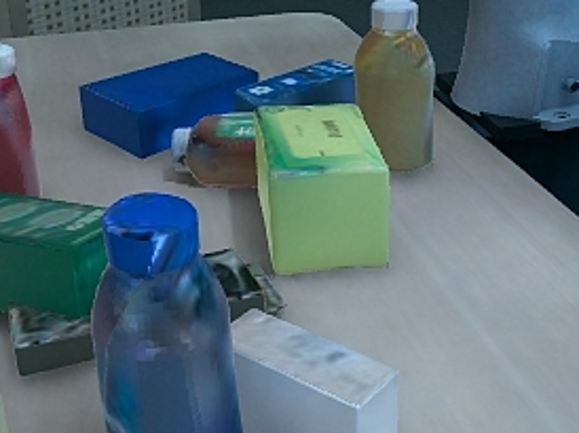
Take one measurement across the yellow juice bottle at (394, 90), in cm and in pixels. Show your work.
Physical size ≈ 12.9 cm
Edge pixels: (394, 31), (394, 173)
Size in the image = 173 − 31 = 142 px
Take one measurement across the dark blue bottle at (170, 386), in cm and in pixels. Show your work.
Physical size ≈ 6.2 cm
Edge pixels: (99, 396), (236, 377)
Size in the image = √((236 − 99)² + (396 − 377)²) = 138 px
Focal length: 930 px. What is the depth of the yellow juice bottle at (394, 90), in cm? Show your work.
Depth = focal length × physical size ÷ size in the image = 930 × 12.9 ÷ 142 = 84.5 cm
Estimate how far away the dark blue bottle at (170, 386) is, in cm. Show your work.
Depth = focal length × physical size ÷ size in the image = 930 × 6.2 ÷ 138 = 41.8 cm
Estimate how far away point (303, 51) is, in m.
1.181
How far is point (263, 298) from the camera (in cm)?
62.0
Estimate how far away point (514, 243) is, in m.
0.729
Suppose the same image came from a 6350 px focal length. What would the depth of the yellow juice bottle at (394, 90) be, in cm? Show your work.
Depth = focal length × physical size ÷ size in the image = 6350 × 12.9 ÷ 142 = 576.9 cm
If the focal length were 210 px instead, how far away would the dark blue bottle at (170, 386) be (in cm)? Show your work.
Depth = focal length × physical size ÷ size in the image = 210 × 6.2 ÷ 138 = 9.4 cm
